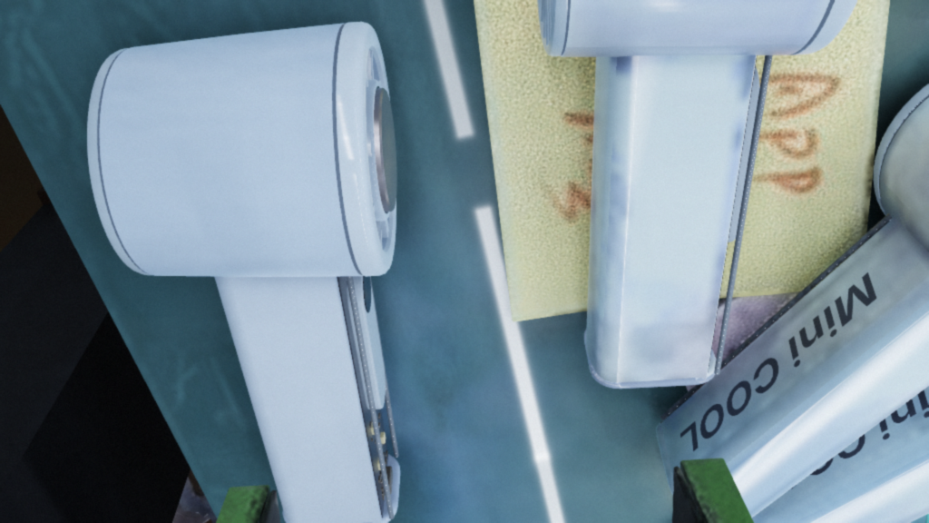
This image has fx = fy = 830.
Distance from the fingertips to the pale blue fan at (664,281): 9.0 centimetres.
To be in line with the surface at (855,330), the fingertips should slide 10.4 centimetres to the right.
In the wrist camera image, pointing straight at the surface at (767,79) requires the gripper to move up.
The lateral offset of the surface at (894,385) from the gripper fingertips is 11.5 centimetres to the right.
The sideways correction needed to align the end effector with the surface at (767,79) is 6.6 centimetres to the right.
The estimated depth of the surface at (767,79) from the camera is 18.6 centimetres.
